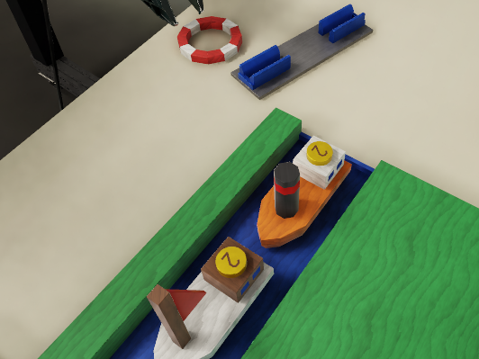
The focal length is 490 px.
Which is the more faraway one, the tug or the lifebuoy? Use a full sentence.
Of the tug and the lifebuoy, the one farther from the camera is the lifebuoy.
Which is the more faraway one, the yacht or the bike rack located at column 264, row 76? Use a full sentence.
Of the yacht and the bike rack located at column 264, row 76, the one farther from the camera is the bike rack.
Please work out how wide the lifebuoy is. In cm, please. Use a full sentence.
The width across the lifebuoy works out to 6.2 cm.
